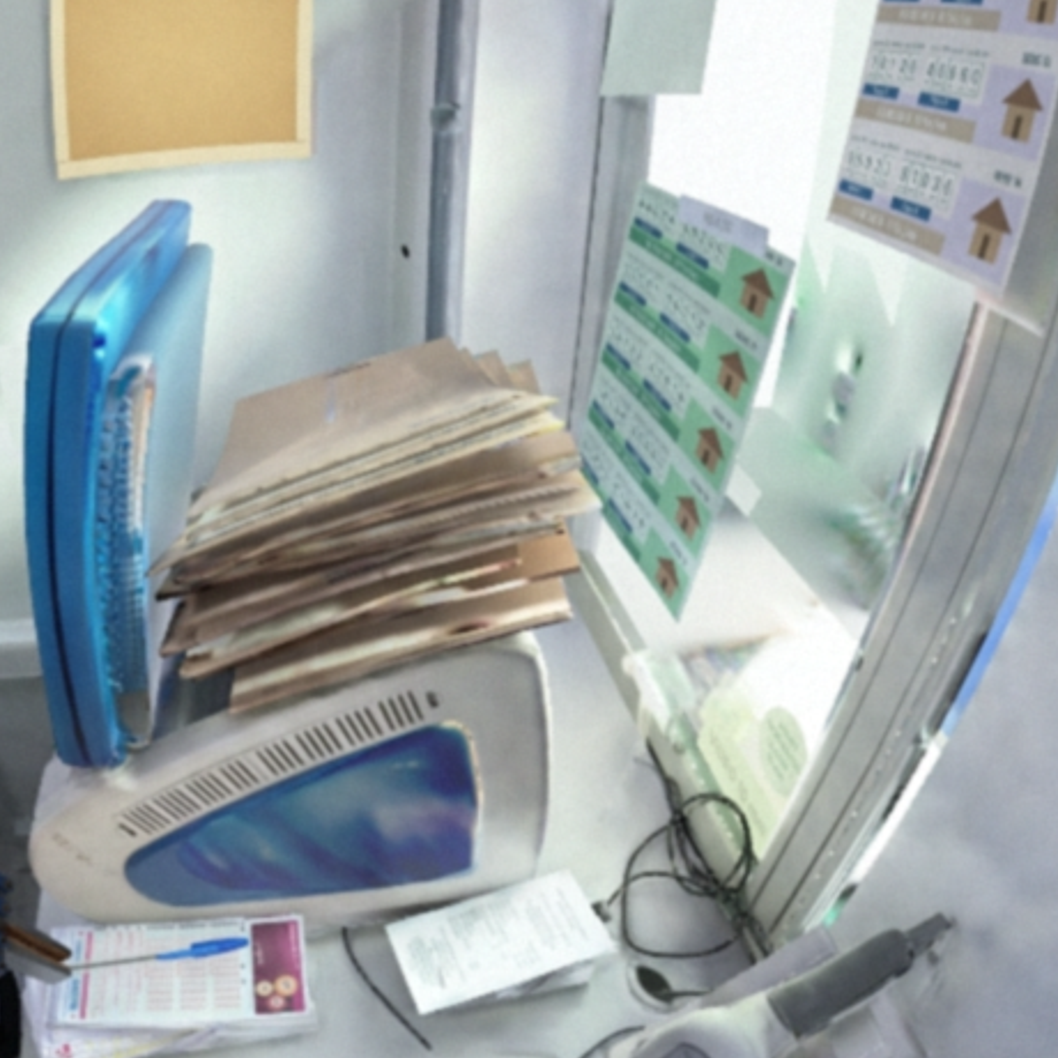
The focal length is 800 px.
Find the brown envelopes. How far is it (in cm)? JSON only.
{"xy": [479, 458], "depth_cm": 49.4}
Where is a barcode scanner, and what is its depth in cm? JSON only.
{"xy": [721, 1047], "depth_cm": 33.5}
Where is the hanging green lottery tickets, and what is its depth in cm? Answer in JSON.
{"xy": [684, 327], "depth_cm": 65.0}
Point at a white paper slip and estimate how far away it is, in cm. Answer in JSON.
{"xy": [548, 918], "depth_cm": 57.2}
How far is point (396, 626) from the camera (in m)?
0.457
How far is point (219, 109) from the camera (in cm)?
88.0
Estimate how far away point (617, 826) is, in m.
0.723
